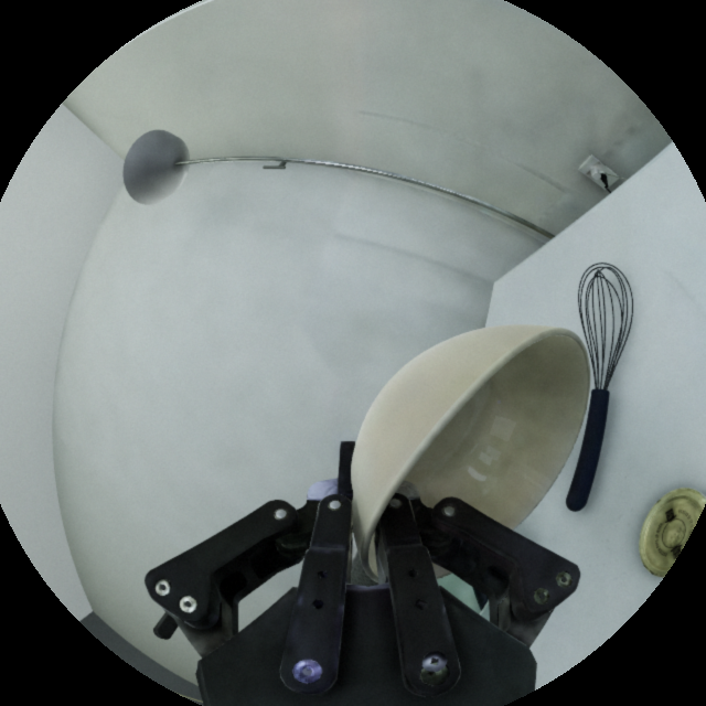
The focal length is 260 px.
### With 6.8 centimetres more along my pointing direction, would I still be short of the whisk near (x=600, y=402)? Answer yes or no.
No.

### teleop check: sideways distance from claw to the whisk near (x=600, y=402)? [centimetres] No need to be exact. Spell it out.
Twenty-three centimetres right.

